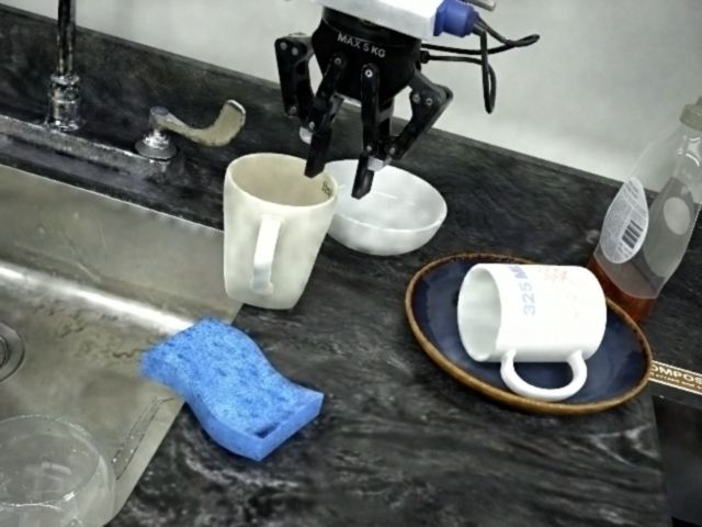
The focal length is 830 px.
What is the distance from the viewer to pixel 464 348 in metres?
0.711

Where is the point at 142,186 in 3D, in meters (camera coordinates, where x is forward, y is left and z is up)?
(0.839, 0.211, 0.078)

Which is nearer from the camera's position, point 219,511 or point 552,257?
point 219,511

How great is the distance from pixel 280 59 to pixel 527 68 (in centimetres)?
30.3

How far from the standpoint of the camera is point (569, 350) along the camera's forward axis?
2.226 feet

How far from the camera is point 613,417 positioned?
690 millimetres

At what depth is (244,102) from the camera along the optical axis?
0.880 m

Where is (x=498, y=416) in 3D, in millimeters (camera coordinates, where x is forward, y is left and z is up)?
(660, -117, -122)

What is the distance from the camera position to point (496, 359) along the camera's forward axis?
0.671 meters

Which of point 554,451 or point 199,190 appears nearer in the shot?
point 554,451

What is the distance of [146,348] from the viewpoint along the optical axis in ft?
2.796

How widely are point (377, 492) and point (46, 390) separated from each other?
37.7cm

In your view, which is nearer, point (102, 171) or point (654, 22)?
point (654, 22)

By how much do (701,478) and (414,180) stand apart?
0.403 metres

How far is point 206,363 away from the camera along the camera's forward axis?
602 millimetres

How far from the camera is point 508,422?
0.657 meters

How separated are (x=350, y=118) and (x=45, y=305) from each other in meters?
0.377
